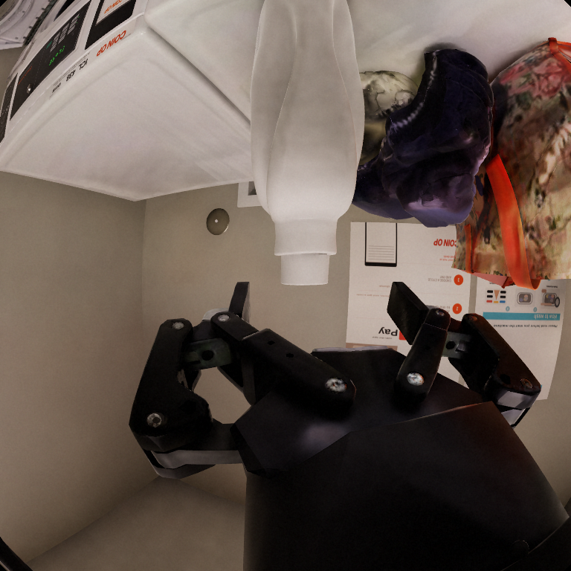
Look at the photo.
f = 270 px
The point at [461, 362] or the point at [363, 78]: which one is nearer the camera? point at [461, 362]
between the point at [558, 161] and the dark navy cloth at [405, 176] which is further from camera dark navy cloth at [405, 176]
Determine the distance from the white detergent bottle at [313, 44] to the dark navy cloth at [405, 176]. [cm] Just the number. 27.3
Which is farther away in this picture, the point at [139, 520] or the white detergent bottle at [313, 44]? point at [139, 520]
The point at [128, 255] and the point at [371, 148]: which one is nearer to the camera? point at [371, 148]
